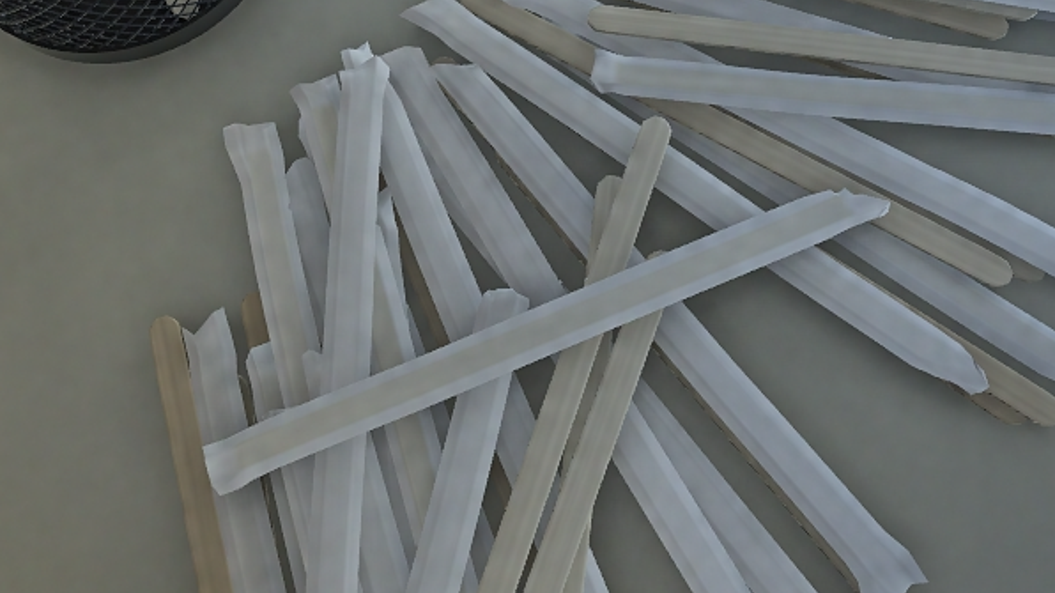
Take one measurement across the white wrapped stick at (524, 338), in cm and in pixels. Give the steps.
Actual size ≈ 14.7 cm
Endpoints: (209, 472), (864, 194)
Apparent size = √((864 - 209)² + (472 - 194)²) = 712 px
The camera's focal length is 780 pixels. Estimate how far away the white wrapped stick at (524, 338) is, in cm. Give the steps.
Depth = focal length × actual size / apparent size = 780 × 14.7 / 712 = 16.1 cm
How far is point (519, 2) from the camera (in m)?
0.188
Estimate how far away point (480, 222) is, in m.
0.175
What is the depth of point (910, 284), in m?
0.170
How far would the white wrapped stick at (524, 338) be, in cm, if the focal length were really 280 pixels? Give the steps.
Depth = focal length × actual size / apparent size = 280 × 14.7 / 712 = 5.8 cm
